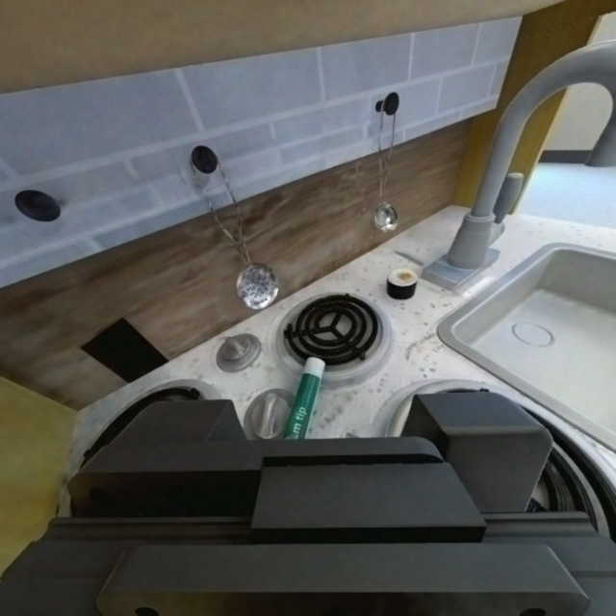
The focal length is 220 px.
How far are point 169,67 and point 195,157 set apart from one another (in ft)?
0.177

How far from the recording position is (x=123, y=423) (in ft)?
0.654

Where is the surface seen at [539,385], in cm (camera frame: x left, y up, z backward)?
(-25.3, -8.5, -23.6)

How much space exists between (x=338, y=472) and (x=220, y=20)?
173 millimetres

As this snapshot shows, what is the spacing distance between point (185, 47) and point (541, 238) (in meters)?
0.451

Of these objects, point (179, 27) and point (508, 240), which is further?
point (508, 240)

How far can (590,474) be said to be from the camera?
123 mm

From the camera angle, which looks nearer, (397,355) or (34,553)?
(34,553)

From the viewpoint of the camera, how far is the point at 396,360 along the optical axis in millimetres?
216

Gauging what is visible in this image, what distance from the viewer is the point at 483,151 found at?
36.4cm

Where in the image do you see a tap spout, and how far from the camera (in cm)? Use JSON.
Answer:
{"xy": [581, 64], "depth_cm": 14.7}

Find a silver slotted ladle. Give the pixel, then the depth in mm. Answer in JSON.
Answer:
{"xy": [253, 266], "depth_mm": 230}

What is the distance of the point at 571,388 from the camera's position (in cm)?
22.9

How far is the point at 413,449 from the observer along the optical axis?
1.35 inches

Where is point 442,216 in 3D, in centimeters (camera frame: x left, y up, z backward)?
(-25.9, 17.8, -41.8)

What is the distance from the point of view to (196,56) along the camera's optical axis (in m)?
0.133

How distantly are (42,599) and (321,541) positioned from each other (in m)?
0.034

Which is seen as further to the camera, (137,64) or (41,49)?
(137,64)

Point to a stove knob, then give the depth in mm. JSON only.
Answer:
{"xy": [275, 414], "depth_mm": 188}

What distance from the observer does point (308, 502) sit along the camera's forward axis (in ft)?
0.096
